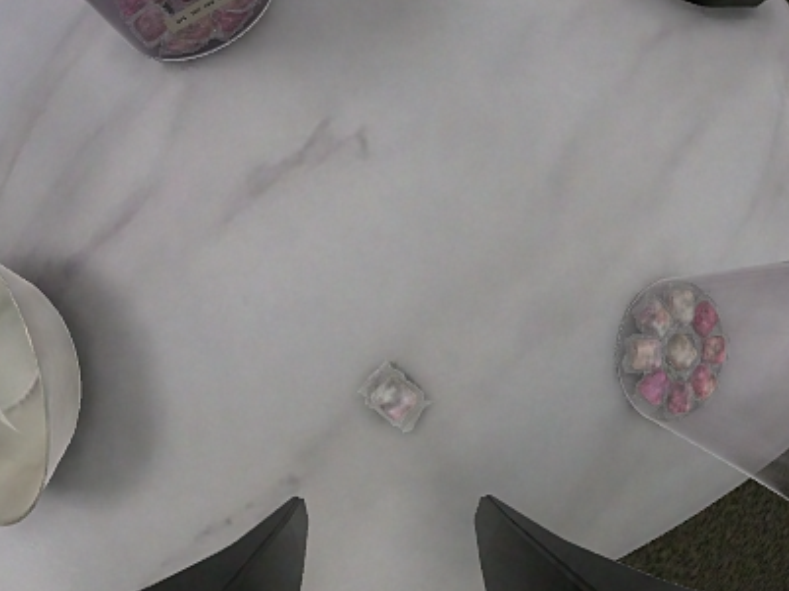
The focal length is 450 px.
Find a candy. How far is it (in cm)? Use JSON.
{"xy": [393, 399], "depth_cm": 17.1}
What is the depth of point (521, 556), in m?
0.076
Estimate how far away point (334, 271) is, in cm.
17.3
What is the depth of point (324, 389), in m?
0.179
